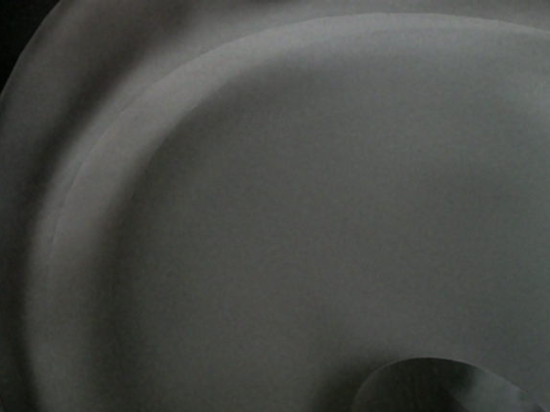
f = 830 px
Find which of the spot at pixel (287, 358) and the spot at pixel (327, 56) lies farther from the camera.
The spot at pixel (287, 358)
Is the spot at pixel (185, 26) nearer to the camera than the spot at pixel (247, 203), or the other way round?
The spot at pixel (185, 26)
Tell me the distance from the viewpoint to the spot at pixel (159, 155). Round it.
12 cm
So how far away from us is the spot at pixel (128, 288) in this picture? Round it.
14 cm
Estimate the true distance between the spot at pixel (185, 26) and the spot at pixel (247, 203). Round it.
3 cm
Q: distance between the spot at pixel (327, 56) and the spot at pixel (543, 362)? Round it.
5 cm
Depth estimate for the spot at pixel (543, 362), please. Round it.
10 cm
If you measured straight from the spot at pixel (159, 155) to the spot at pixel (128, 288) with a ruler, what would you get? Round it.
3 cm
